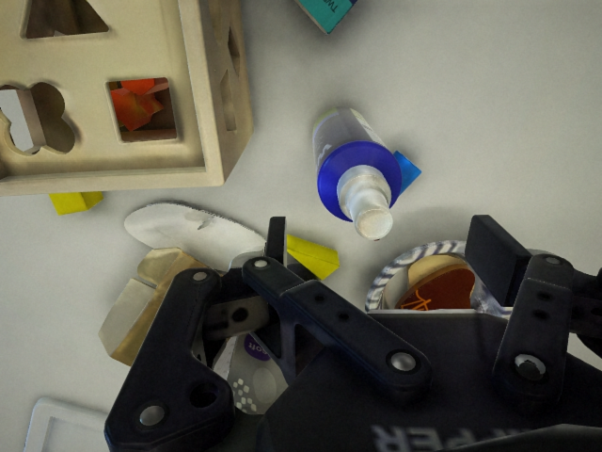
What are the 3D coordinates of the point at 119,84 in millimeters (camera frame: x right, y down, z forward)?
(-153, -120, 316)

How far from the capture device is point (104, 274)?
16.12 inches

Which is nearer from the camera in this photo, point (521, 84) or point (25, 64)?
point (25, 64)

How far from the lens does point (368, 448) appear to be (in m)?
0.07

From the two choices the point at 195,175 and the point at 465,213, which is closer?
the point at 195,175

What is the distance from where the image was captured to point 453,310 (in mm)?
103

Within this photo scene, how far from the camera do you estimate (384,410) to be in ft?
0.24

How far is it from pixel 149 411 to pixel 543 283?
3.92 inches

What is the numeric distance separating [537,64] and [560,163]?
0.10 meters

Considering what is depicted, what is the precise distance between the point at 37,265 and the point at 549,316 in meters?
0.47

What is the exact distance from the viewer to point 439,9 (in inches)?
11.75

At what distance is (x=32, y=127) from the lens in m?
0.25

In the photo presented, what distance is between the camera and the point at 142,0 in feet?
0.60

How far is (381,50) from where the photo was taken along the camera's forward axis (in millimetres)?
311

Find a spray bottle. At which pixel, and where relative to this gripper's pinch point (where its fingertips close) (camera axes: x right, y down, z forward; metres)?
(360, 143), offset (0.000, -0.045, 0.034)

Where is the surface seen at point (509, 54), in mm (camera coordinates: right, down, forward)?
(174, -143, 312)

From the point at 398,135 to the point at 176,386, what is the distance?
0.31m

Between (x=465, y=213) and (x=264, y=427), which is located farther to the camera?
(x=465, y=213)

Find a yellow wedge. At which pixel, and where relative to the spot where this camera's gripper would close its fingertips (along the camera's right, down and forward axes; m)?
(314, 262), offset (-0.020, 0.036, 0.192)
